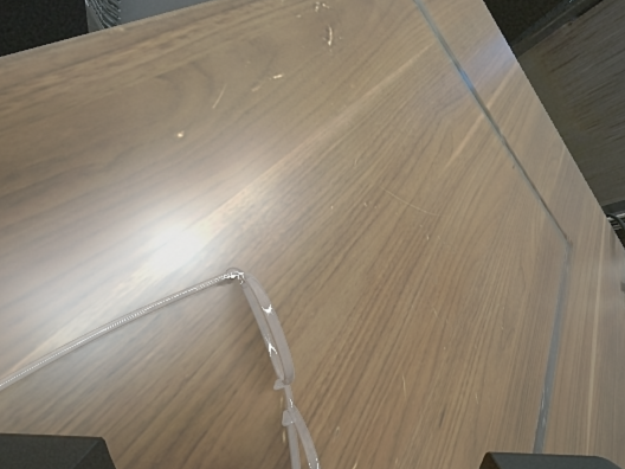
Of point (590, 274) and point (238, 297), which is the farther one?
point (590, 274)

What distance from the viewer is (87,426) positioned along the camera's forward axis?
0.406 feet

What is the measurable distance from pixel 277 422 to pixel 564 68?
74.69 inches

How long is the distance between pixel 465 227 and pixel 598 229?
42.8 cm

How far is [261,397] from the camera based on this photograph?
161 mm

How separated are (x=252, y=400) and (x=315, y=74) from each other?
0.240 m

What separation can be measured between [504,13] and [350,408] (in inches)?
70.59

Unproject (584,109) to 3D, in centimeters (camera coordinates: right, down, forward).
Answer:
(129.0, -58.6, 142.7)

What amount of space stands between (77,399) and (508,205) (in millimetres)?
434

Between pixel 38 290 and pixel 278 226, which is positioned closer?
pixel 38 290

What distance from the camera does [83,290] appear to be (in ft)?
0.450

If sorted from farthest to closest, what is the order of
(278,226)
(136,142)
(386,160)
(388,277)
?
(386,160)
(388,277)
(278,226)
(136,142)

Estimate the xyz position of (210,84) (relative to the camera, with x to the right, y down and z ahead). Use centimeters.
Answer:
(-6.3, -9.3, 20.0)

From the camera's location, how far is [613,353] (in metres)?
0.429

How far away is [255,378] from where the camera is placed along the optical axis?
16.2 centimetres

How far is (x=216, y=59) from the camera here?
0.208 meters

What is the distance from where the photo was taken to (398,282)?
0.779 ft

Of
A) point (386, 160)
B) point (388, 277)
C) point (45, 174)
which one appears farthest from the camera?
point (386, 160)

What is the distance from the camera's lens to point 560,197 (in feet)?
1.554

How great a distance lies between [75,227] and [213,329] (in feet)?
0.257

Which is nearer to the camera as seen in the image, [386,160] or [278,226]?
[278,226]

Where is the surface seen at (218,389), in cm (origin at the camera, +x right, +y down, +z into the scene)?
(-4.7, 7.9, 15.2)

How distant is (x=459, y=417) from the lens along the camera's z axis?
9.12 inches
